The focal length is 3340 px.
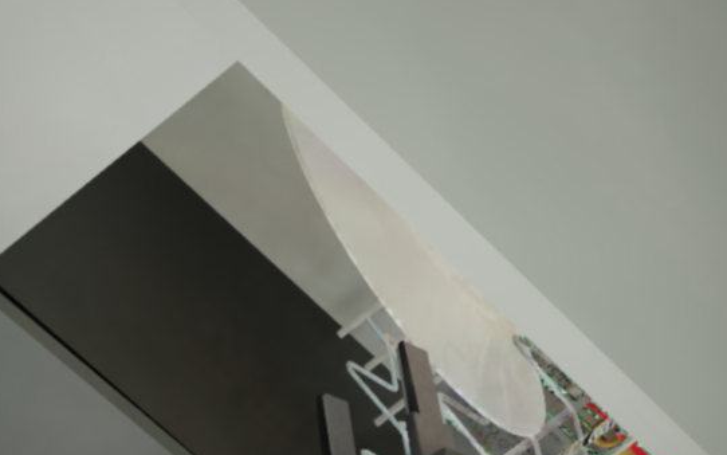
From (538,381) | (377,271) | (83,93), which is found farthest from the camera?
(538,381)

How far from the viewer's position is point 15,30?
5.643 feet

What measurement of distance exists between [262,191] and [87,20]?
1.475ft

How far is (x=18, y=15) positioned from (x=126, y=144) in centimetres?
9.6

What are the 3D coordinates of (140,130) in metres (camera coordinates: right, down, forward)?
(-0.118, -0.051, 1.759)

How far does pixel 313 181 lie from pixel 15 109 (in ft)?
0.730

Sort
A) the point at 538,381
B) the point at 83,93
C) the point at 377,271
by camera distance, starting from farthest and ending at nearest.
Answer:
the point at 538,381
the point at 377,271
the point at 83,93

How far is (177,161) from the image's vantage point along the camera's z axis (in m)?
2.139

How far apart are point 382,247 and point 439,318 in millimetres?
53

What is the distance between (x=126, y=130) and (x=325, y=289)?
1.520 feet

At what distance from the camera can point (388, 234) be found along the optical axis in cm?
192.3

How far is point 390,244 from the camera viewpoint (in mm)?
1919

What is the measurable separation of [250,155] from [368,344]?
0.169 meters

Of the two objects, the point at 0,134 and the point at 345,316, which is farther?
the point at 345,316

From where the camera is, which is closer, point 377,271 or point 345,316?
point 377,271

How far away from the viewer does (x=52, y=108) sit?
1.746 m

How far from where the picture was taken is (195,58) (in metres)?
1.739

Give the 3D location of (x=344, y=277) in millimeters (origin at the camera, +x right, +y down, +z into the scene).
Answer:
(-13, 33, 2197)

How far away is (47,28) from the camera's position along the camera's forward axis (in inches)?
67.78

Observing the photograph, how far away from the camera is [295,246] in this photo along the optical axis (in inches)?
85.87

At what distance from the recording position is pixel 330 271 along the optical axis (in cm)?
219.4

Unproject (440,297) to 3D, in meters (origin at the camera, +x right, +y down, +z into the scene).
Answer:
(0.045, 0.040, 1.930)

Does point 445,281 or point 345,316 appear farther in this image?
point 345,316
